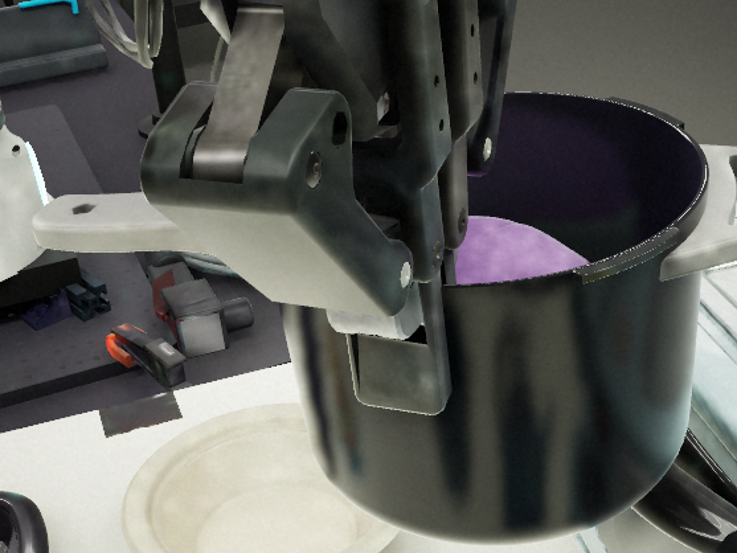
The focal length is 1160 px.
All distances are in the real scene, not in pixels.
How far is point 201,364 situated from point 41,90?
72.4 cm

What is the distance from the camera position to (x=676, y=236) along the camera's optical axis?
255mm

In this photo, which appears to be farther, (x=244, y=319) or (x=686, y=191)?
(x=244, y=319)

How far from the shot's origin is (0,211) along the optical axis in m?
0.901

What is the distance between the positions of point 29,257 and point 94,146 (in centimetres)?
39.6

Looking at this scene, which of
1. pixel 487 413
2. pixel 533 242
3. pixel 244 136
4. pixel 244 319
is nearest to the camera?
pixel 244 136

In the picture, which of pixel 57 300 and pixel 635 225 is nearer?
pixel 635 225

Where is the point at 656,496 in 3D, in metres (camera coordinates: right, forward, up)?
(0.091, 0.366, -0.070)

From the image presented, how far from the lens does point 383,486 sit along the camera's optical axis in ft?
0.950

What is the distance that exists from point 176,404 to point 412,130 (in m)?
0.584

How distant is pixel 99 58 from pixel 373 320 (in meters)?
1.369

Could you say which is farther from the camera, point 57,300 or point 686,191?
point 57,300

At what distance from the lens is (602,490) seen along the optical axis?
11.15 inches

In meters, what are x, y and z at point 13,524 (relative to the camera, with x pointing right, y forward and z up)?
(-0.196, 0.646, -0.137)

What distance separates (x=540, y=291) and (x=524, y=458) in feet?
0.152

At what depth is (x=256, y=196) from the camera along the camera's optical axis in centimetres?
17.2

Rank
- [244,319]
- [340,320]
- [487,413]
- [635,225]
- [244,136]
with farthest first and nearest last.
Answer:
[244,319], [635,225], [487,413], [340,320], [244,136]

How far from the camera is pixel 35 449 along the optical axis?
0.738 metres

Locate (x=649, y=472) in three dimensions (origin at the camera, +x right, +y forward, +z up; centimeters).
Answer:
(7.1, 29.1, -5.0)

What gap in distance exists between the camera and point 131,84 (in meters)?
1.473

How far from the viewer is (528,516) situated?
28.2cm

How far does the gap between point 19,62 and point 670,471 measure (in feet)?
4.281

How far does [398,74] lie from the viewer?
20.5cm
